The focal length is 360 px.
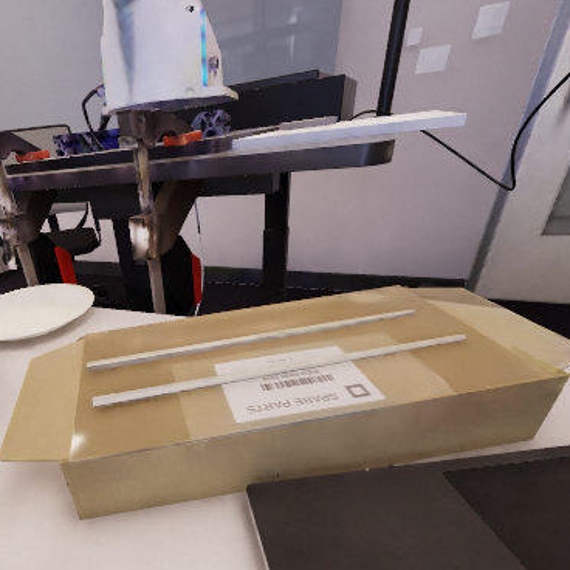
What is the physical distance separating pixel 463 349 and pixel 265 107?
87.5cm

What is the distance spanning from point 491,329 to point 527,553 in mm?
135

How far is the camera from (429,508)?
0.176m

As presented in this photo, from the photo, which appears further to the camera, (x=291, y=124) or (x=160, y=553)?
(x=291, y=124)

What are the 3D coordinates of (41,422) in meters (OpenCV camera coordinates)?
(-0.129, 0.071, 0.151)

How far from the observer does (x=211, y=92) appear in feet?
1.642

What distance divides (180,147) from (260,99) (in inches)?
25.78

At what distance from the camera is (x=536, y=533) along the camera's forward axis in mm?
173

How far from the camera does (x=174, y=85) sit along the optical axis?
1.548 feet

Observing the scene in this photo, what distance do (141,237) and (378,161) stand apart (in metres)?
0.203

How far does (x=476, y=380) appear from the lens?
220 millimetres

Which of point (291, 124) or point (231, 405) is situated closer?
point (231, 405)

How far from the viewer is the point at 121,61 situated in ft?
1.507

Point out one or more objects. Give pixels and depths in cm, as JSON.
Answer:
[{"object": "chopstick", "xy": [147, 392], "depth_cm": 17.4}, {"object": "white plate", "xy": [68, 302], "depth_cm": 39.3}, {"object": "brown cardboard package", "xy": [361, 409], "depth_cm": 18.8}]

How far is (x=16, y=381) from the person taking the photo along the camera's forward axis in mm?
244

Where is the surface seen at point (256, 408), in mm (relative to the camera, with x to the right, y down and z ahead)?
(-18, 64, 179)

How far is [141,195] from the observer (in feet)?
1.127
